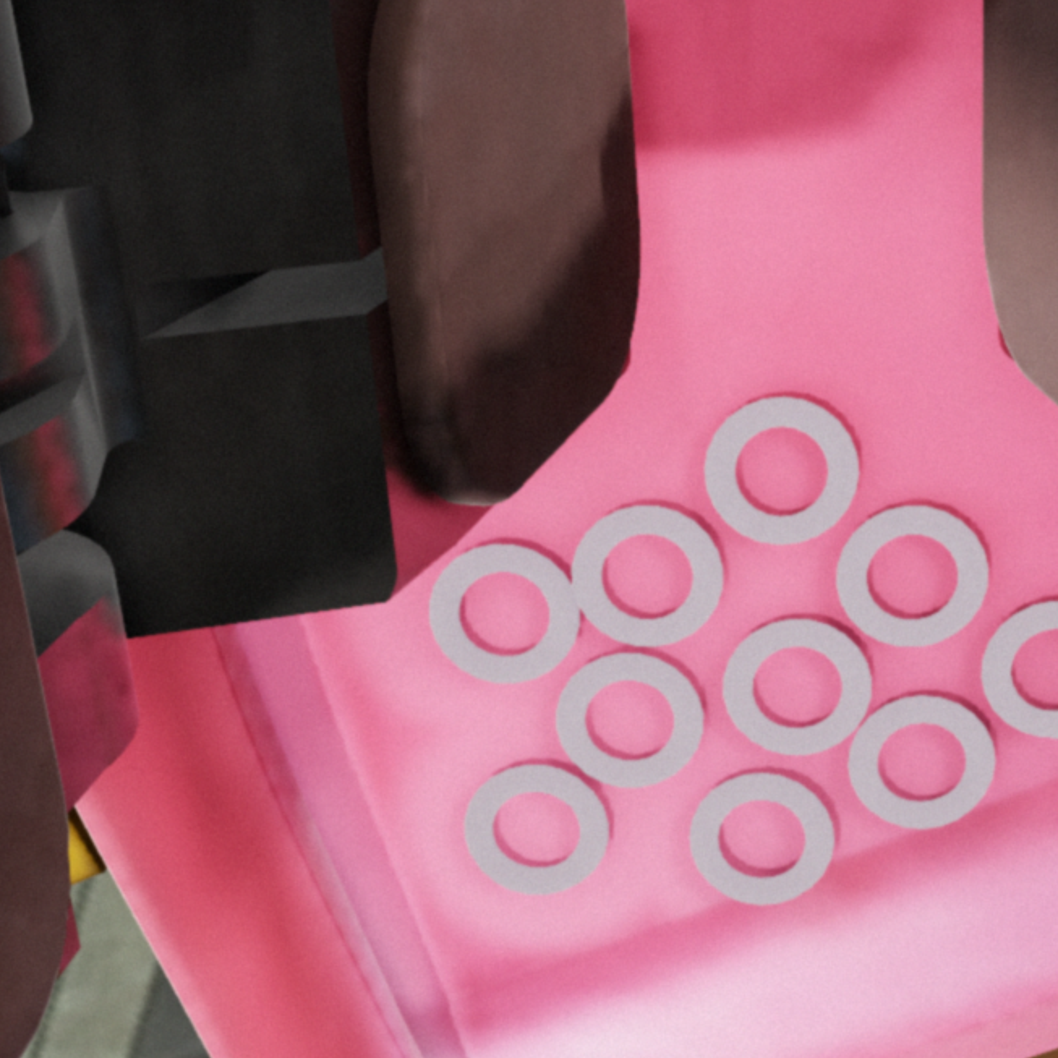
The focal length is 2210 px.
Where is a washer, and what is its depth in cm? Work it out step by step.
Position in the image: (653, 767)
Edge pixels: (556, 720), (702, 720)
Size in the image = 702 - 556 = 146 px
Actual size ≈ 1.3 cm
Distance = focal length * actual size / size in the image = 2210 * 1.3 / 146 = 19.7 cm
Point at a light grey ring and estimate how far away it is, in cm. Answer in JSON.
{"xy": [1002, 691], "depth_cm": 19.4}
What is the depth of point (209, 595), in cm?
10.9
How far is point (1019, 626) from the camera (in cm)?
19.1
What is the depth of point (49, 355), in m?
0.097
